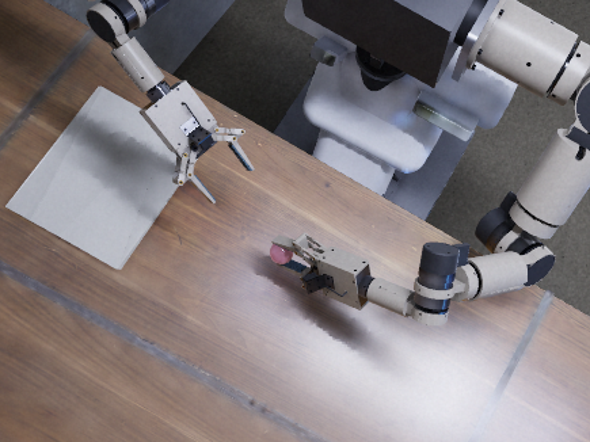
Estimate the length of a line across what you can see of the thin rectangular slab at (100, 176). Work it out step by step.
Physical span ≈ 24.1 cm
Edge pixels: (53, 144), (157, 216)
Span in the image = √((157 - 53)² + (216 - 144)²) = 126 px
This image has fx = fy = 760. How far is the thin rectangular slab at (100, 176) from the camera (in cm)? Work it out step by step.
Distance from the camera = focal length · physical span / span in the image = 760 · 24.1 / 126 = 145.4 cm
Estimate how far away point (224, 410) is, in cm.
133.1
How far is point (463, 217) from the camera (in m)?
2.458
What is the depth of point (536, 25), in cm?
123.8
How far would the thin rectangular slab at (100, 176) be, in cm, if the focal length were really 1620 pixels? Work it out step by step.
Distance from the camera = focal length · physical span / span in the image = 1620 · 24.1 / 126 = 309.9 cm
